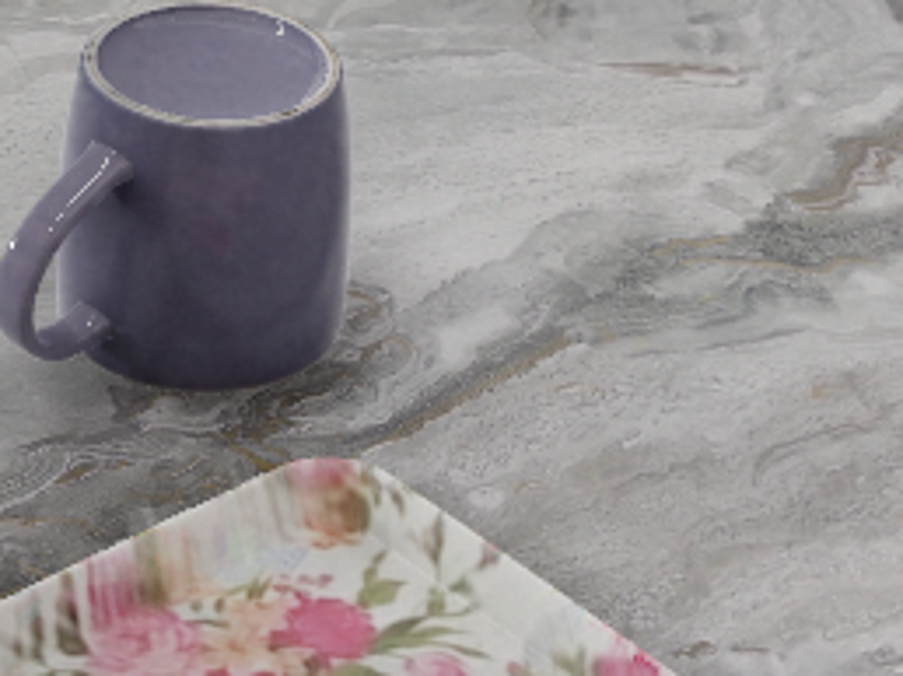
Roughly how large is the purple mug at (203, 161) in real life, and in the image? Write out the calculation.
Physical size ≈ 11.7 cm
Edge pixels: (147, 388), (243, 3)
Apparent size = √((243 - 147)² + (388 - 3)²) = 397 px
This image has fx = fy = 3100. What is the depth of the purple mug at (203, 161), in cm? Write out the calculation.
Distance = focal length · physical size / apparent size = 3100 · 11.7 / 397 = 91.4 cm
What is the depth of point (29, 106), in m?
1.02
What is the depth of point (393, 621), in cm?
81.8
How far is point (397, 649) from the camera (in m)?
0.81
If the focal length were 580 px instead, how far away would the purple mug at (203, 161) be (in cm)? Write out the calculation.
Distance = focal length · physical size / apparent size = 580 · 11.7 / 397 = 17.1 cm
